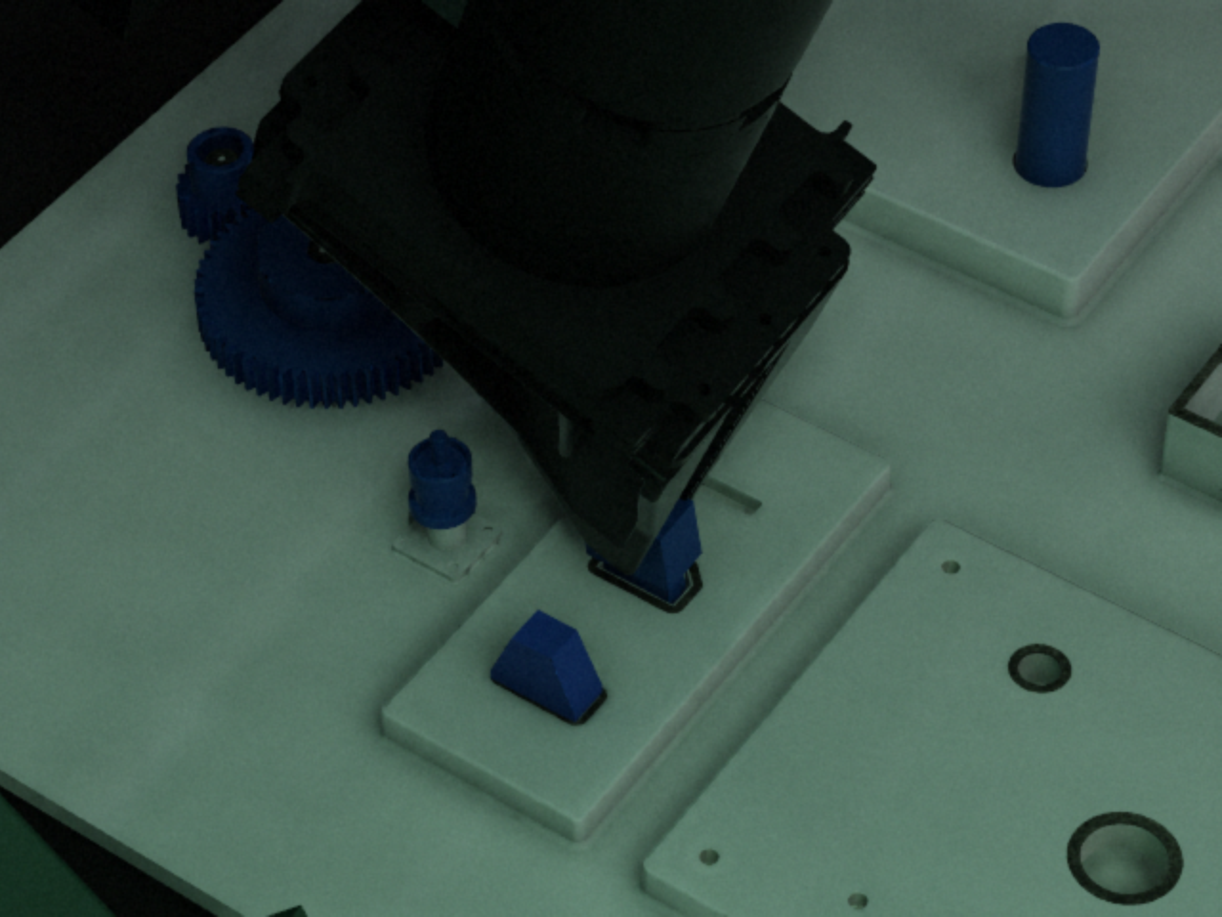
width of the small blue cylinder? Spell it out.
Sixteen millimetres.

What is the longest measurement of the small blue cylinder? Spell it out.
Thirty-nine millimetres.

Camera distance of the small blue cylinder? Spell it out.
Eight hundred fourteen millimetres.

